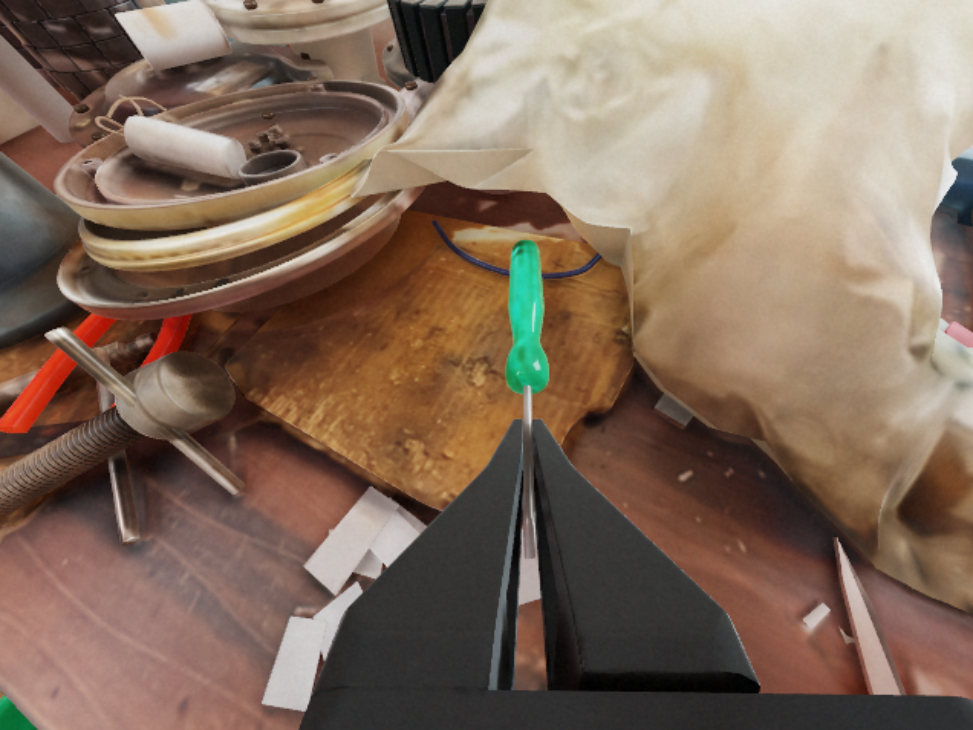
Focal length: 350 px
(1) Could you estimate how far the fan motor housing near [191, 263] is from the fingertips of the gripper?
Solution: approx. 0.159 meters
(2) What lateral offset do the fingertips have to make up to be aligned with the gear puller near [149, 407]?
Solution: left 0.155 meters
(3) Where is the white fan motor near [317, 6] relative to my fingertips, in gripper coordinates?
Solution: left 0.158 meters, up 0.179 meters, forward 0.264 meters
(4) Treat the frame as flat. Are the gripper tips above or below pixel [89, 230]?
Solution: below
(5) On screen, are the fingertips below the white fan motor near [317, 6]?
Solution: yes
